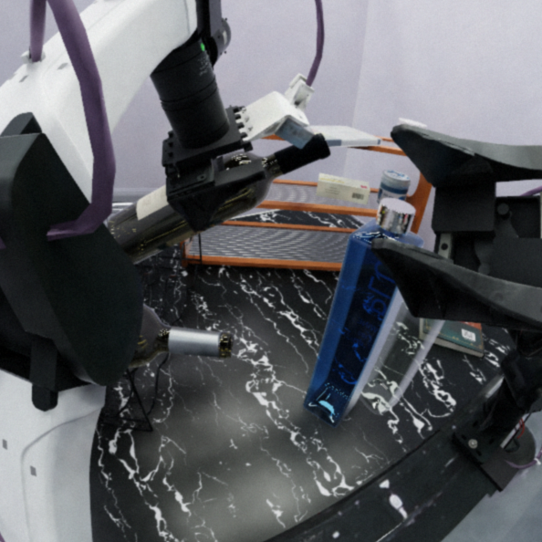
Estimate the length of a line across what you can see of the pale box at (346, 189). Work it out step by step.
True size ≈ 11.0 cm
Endpoints: (317, 184), (369, 193)
Size in pixels = √((369 − 317)² + (193 − 184)²) = 53 px
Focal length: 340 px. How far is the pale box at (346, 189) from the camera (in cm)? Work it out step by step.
Distance = focal length × true size / size in pixels = 340 × 11.0 / 53 = 70.6 cm
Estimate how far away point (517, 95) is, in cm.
47.4
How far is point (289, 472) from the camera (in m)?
0.36
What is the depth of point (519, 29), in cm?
40.8
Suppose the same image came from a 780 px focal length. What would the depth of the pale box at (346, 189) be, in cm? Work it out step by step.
Distance = focal length × true size / size in pixels = 780 × 11.0 / 53 = 161.9 cm
